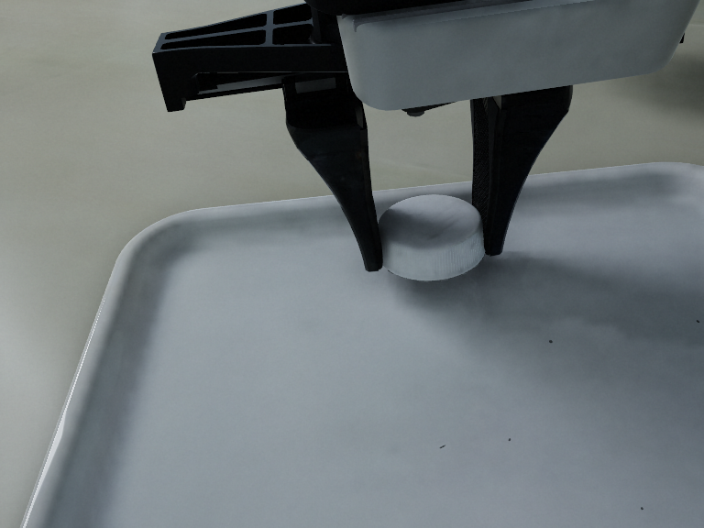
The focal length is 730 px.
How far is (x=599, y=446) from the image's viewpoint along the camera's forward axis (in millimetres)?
216

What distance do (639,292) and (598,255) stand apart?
25 millimetres

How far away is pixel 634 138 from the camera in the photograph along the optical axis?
35.0 cm

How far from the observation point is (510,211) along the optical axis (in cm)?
25.5

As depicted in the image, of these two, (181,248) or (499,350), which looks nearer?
(499,350)

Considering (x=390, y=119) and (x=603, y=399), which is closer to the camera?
(x=603, y=399)

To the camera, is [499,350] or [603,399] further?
[499,350]

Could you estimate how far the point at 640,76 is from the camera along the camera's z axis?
0.40 metres

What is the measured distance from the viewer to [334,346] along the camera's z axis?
10.21 inches

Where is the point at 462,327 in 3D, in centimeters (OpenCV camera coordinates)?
(4.0, 2.3, 26.0)

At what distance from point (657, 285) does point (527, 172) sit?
6.9cm

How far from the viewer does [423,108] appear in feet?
0.69

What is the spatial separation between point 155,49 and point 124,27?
1.158ft

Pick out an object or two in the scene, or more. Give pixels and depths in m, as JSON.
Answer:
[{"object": "bottle cap", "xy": [444, 248], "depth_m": 0.254}]

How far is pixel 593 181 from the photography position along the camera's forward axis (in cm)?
30.7

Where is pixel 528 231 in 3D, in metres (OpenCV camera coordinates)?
(0.072, -0.013, 0.298)

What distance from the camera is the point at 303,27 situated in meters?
0.23

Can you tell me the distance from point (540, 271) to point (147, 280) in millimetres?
157
